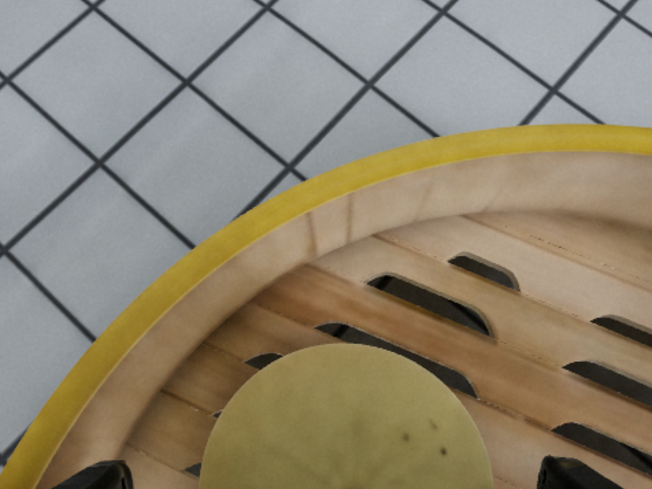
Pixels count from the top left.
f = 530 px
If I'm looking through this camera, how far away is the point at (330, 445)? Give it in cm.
Looking through the camera, the point at (330, 445) is about 8.5 centimetres away.

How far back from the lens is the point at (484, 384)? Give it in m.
The range from the camera to the point at (484, 384) is 0.123 metres.

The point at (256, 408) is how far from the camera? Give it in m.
From the viewpoint of this photo, the point at (256, 408) is 0.093 metres away.

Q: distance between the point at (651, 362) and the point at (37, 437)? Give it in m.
Straight-line distance, the point at (651, 362) to the point at (37, 437): 0.130 metres.

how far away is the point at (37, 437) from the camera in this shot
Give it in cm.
In camera coordinates, the point at (37, 437) has a depth of 8.6 centimetres.

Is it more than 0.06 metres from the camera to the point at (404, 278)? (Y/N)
Y

